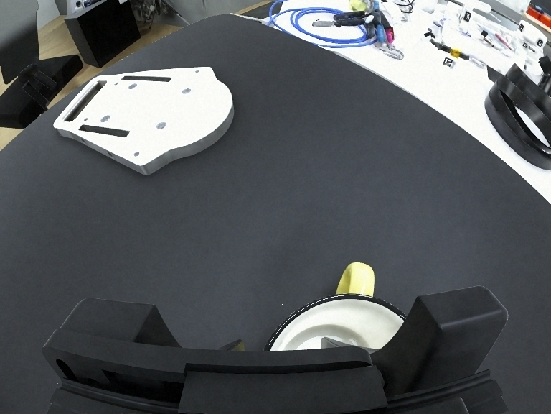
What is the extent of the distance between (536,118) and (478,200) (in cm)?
22.3

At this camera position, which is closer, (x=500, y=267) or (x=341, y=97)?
(x=500, y=267)

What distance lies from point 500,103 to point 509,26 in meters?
0.994

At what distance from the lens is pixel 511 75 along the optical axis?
35.6 cm

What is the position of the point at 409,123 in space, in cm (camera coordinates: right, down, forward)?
(18.0, -11.1, 34.4)

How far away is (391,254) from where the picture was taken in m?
0.255

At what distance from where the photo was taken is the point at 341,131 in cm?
33.4

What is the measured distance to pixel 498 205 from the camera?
0.921 feet

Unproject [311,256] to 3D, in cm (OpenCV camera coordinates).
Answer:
(3.3, 4.5, 25.5)

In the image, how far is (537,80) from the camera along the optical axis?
50.3 centimetres

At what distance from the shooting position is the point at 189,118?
0.320m

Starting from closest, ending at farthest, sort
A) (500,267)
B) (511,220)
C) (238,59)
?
(500,267)
(511,220)
(238,59)

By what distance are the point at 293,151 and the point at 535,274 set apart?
332mm

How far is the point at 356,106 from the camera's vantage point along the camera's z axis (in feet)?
1.176

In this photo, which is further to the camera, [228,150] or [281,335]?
[228,150]

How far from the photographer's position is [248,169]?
0.305m

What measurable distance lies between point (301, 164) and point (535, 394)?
1.234 feet

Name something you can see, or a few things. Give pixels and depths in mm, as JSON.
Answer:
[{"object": "black hoop", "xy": [507, 85], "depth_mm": 347}, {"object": "black hoops", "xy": [537, 156], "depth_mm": 325}]
